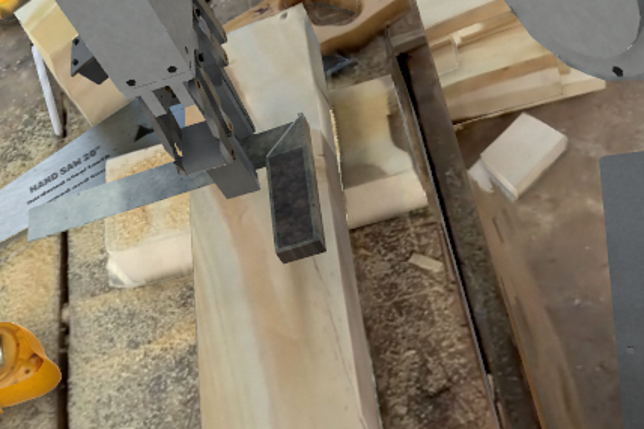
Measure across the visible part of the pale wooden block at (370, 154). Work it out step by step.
Real size ~ 10.6 cm
Edge pixels: (352, 85), (388, 218)
Size in the image = sqrt((388 - 352)**2 + (218 - 85)**2) = 138 px
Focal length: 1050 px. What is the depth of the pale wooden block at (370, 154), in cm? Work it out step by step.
Distance from the camera = focal length * real size / size in the image = 1050 * 10.6 / 138 = 80.7 cm
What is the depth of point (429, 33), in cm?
176.2
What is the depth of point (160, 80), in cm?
53.7
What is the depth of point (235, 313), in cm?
66.1
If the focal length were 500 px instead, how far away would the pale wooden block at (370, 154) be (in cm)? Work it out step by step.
Distance from the camera = focal length * real size / size in the image = 500 * 10.6 / 138 = 38.4 cm
